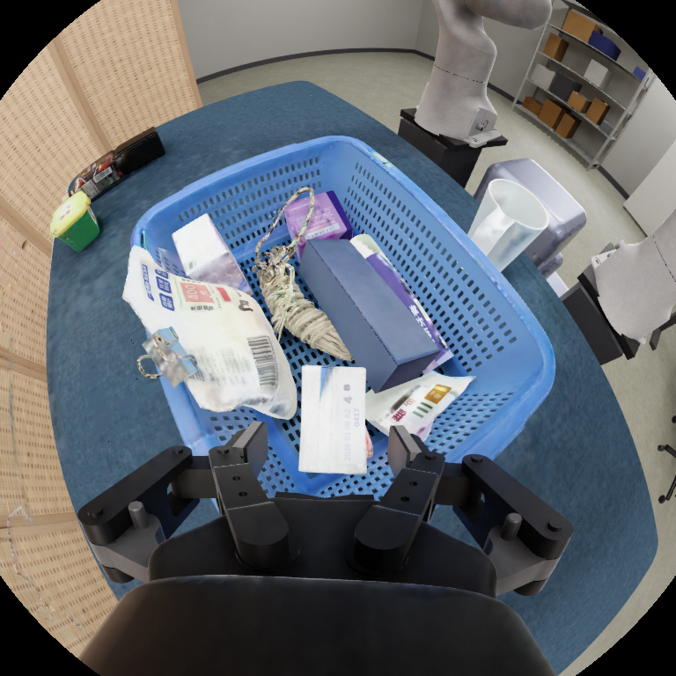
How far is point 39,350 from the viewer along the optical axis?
61.5 centimetres

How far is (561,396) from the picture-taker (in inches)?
10.86

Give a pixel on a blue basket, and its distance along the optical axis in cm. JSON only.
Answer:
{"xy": [525, 374], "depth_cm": 19.6}

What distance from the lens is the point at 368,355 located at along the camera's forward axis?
220 mm

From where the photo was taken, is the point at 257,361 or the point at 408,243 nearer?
the point at 257,361

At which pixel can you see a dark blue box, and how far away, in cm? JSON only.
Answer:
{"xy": [376, 315], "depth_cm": 22.2}

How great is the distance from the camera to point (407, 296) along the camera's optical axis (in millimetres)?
265

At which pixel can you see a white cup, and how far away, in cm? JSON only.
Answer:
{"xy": [502, 205], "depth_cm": 28.7}

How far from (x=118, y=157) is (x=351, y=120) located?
0.485 m

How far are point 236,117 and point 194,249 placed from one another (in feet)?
1.656

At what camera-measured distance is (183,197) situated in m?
0.235

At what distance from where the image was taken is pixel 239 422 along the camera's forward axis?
8.40 inches

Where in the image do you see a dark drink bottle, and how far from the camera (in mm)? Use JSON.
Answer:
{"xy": [131, 155], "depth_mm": 379}

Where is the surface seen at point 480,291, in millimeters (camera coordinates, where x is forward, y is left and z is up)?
(222, -122, 40)

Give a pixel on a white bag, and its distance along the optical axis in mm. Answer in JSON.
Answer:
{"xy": [227, 359], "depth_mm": 176}

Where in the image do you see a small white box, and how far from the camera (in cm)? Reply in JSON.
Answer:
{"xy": [341, 434], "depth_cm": 15.7}

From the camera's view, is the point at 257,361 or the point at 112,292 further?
the point at 112,292

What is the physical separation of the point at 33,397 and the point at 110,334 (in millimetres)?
779

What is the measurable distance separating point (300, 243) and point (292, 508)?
0.846ft

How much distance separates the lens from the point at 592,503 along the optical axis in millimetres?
221

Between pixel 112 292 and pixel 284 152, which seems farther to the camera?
pixel 112 292

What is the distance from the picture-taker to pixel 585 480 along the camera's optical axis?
0.235m

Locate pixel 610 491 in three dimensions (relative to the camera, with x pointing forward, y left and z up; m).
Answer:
(0.224, -0.382, -0.215)
